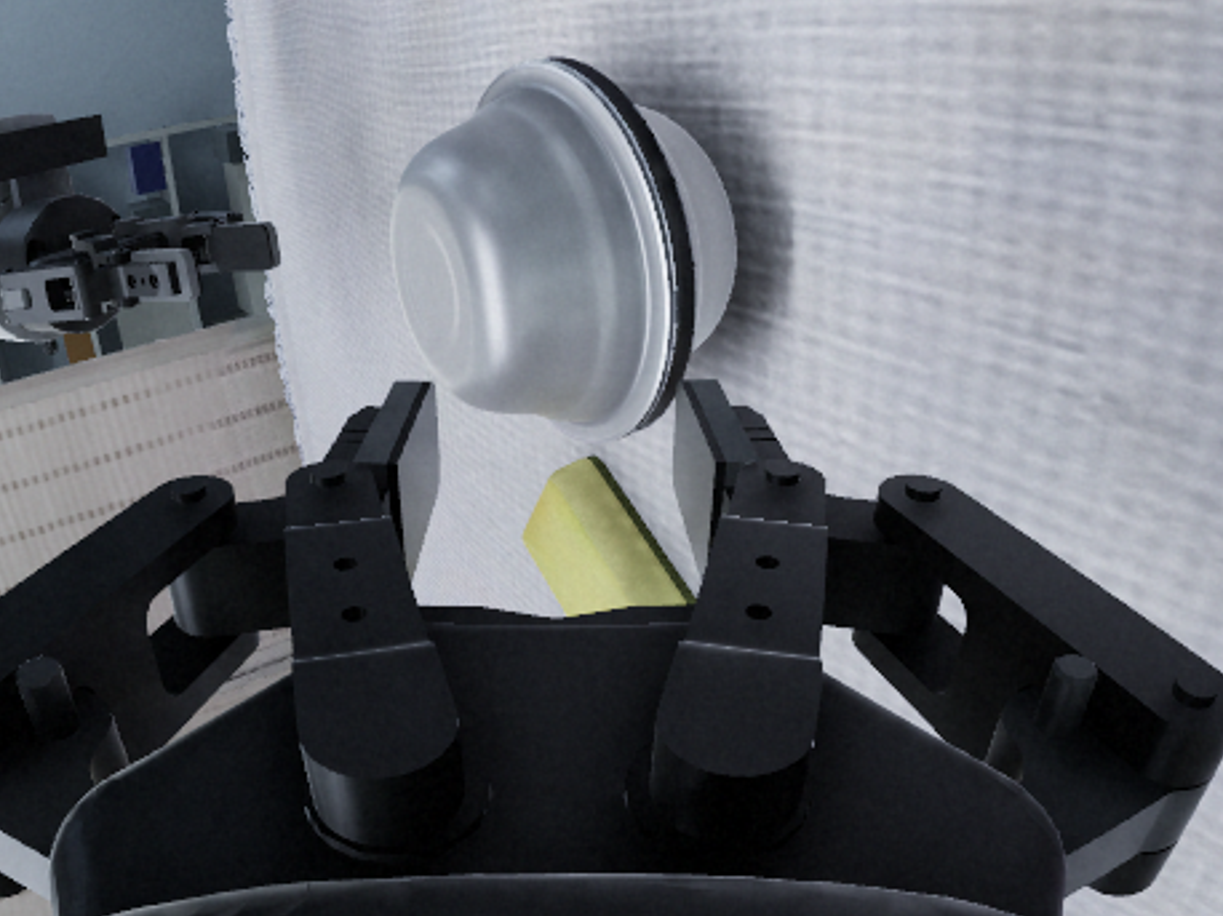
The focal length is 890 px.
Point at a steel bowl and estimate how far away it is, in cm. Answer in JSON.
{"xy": [487, 268], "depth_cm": 24.9}
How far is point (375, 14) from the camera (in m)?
0.520
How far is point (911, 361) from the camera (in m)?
0.244
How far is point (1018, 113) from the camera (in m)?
0.194
